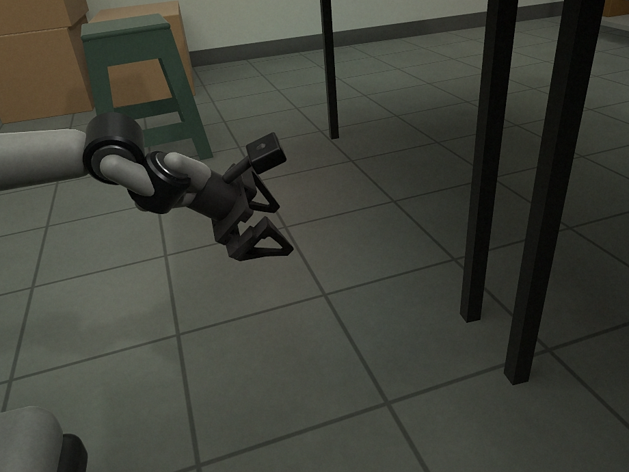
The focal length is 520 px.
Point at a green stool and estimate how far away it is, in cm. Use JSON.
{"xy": [130, 37], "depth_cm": 164.2}
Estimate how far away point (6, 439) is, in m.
0.650
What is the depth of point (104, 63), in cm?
164.5
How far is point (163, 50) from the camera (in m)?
1.688
